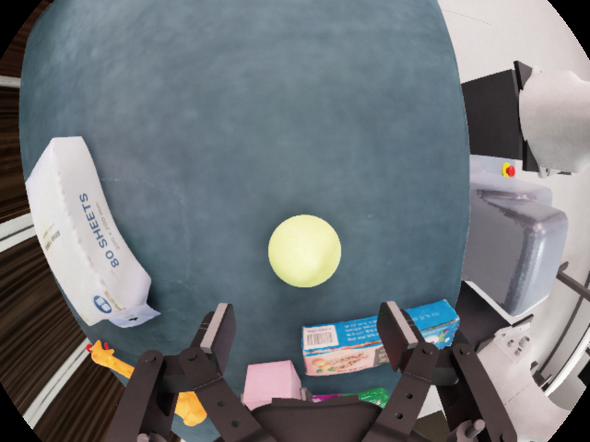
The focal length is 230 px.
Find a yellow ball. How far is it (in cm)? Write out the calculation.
Location: (291, 246)
Endpoints: (268, 251), (340, 251)
Size in pixels = 340 − 268 = 72 px
Actual size ≈ 6.3 cm
Depth = focal length × actual size / size in pixels = 230 × 6.3 / 72 = 20.1 cm
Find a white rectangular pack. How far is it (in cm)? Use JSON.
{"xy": [77, 227], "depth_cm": 17.2}
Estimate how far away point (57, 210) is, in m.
0.157
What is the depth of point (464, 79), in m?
0.799
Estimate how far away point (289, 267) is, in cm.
18.5
